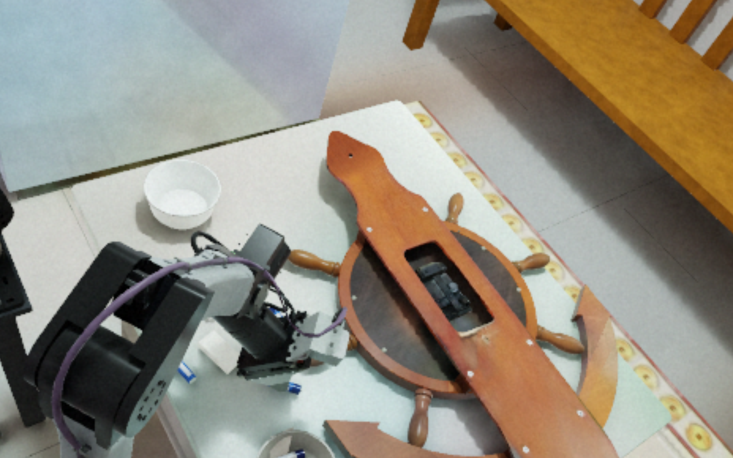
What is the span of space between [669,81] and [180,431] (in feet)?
5.66

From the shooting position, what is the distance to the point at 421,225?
3.710 feet

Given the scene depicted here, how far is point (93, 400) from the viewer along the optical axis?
48.0 cm

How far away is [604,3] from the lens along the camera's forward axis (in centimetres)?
225.2

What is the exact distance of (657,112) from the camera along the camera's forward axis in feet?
6.26

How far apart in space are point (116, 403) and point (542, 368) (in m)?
0.70

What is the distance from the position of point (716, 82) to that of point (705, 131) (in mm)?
294

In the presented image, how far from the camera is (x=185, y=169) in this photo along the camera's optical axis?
111.2 centimetres

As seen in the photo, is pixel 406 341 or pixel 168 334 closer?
pixel 168 334

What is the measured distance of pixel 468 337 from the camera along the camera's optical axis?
1.01 m

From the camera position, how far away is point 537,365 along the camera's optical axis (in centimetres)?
100.7

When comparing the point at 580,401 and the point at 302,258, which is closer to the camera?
the point at 580,401

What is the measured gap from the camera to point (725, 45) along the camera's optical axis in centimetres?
208.6

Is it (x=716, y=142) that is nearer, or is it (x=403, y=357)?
(x=403, y=357)

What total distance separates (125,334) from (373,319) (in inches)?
21.24

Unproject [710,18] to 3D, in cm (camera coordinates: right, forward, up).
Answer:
(111.9, 218.9, 68.7)

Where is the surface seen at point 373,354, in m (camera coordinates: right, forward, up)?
(0.011, 0.989, -0.187)
